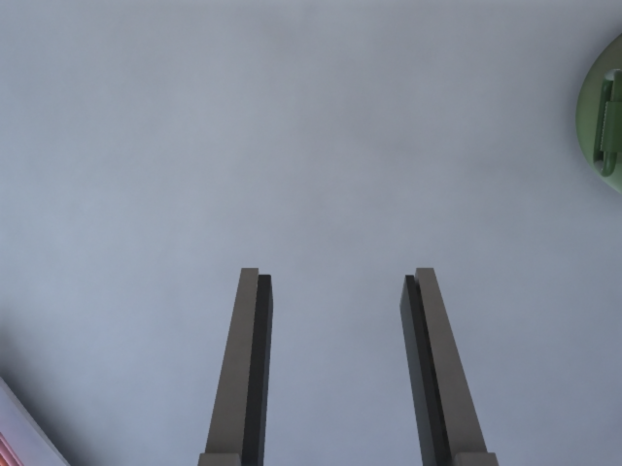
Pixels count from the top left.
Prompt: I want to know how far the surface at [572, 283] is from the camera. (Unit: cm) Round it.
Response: 24 cm.

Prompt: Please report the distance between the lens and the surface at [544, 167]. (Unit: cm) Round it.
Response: 23 cm.

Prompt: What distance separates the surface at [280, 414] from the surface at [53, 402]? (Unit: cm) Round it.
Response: 15 cm.

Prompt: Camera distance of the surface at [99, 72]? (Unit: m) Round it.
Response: 0.27 m.

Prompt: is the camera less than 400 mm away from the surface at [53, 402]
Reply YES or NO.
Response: YES.

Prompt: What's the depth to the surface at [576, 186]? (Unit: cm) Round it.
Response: 23 cm.

